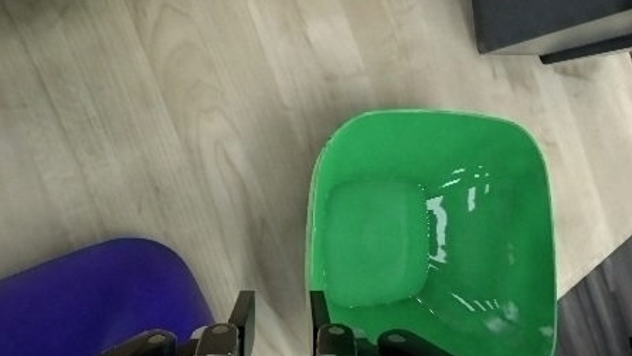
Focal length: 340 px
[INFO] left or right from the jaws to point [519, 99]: right
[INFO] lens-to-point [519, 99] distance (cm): 37.3
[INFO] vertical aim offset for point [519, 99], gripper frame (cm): 13.9 up
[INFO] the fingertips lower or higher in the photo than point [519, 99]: lower
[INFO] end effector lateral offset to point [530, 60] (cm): 27.2 to the right
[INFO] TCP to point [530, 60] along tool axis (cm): 21.5
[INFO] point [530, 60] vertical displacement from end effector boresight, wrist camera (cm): 18.5 up
